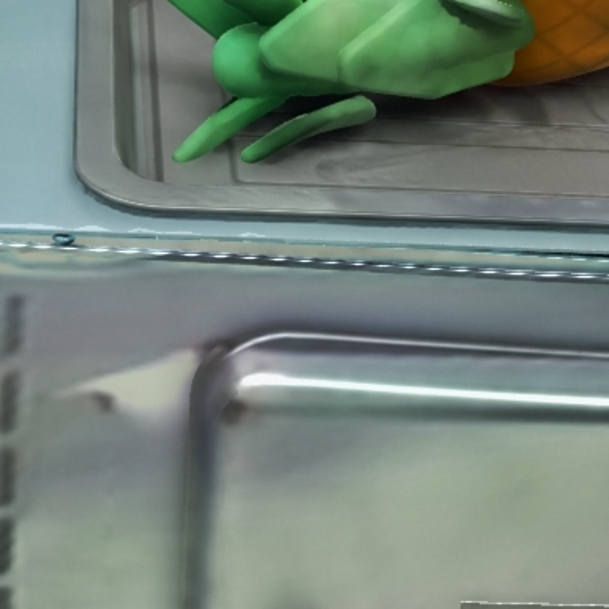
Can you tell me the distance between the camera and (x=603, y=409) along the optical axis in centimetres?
39.6

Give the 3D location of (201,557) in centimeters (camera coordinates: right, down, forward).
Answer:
(-2.4, 6.0, 41.9)

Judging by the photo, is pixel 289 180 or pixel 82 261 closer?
pixel 82 261

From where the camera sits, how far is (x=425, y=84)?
43.0 cm

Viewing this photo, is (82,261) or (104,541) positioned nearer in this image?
(82,261)

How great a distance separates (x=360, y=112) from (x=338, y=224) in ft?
0.16

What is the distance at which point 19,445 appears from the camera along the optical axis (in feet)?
1.33

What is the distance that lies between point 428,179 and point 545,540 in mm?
90

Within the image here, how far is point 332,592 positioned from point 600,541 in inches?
2.54

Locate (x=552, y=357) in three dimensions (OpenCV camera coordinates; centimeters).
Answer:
(5.7, 1.2, 40.2)

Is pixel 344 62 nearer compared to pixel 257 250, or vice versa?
pixel 257 250

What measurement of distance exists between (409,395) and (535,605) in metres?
0.07

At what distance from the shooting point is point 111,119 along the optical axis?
0.41m

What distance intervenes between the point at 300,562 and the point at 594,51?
0.15 metres

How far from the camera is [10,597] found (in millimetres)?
432

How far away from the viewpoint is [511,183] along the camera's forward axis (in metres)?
0.42

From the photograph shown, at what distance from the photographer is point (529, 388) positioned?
0.40 metres

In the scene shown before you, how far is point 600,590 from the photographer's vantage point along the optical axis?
1.404 ft

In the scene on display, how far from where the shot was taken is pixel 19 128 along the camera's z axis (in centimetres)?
40.5

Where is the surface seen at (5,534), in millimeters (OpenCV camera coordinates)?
(-70, 54, 420)

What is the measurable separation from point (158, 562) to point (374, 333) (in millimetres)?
83
